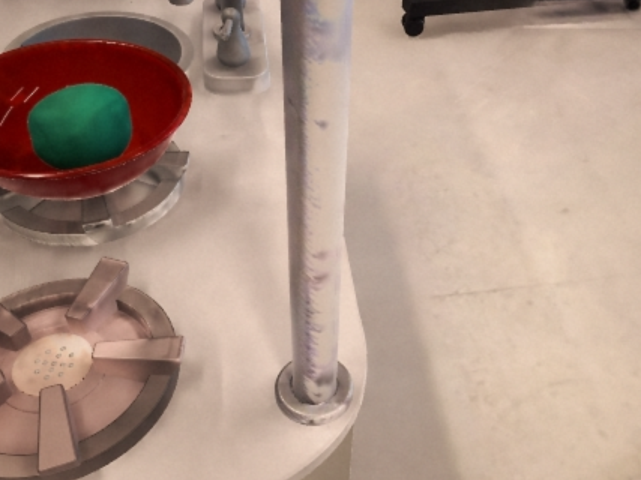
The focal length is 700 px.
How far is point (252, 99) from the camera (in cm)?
62.0
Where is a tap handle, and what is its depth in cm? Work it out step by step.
Position in the image: (227, 45)
Edge pixels: (233, 7), (233, 67)
Size in pixels = 67 - 7 = 60 px
Actual size ~ 5.2 cm
Distance from the camera = focal length * actual size / size in pixels = 700 * 5.2 / 60 = 60.7 cm
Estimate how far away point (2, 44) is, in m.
0.644
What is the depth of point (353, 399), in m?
0.409
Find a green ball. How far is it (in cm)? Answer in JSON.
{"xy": [53, 129], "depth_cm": 44.5}
